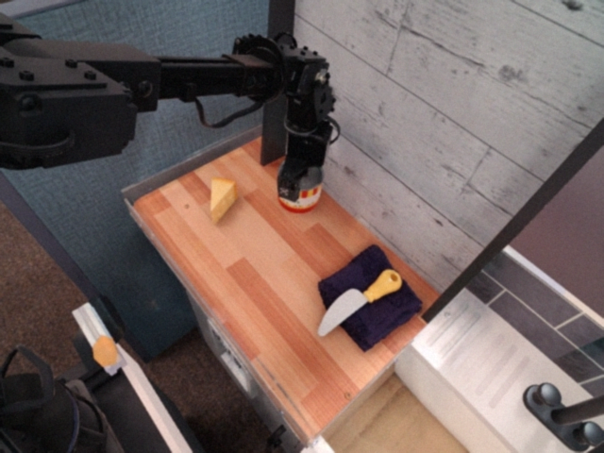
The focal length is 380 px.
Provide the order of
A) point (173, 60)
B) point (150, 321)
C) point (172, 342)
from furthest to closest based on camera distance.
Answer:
point (172, 342) > point (150, 321) > point (173, 60)

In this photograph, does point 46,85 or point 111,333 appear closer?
point 46,85

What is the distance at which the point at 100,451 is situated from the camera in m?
0.355

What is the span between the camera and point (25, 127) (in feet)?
0.440

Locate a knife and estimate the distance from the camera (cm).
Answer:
(383, 285), 47.4 cm

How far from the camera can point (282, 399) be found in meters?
0.417

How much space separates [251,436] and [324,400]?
0.537m

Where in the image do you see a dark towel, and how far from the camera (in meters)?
(365,334), 0.451 meters

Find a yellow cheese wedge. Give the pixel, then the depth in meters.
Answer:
(219, 192), 0.526 meters

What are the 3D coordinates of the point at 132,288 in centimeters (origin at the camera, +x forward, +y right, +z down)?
(71.9, -31.7, 11.6)

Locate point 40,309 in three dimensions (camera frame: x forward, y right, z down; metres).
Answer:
(0.983, -0.671, 0.212)

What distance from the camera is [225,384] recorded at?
91.5 cm

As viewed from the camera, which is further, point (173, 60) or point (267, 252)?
point (267, 252)

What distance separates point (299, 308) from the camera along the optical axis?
479 mm

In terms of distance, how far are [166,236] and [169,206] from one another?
52 mm

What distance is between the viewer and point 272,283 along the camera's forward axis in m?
0.495

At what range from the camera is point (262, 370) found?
17.04 inches

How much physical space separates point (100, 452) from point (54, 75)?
0.351 metres

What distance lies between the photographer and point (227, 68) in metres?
0.263

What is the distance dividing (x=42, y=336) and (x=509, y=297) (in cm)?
102.7
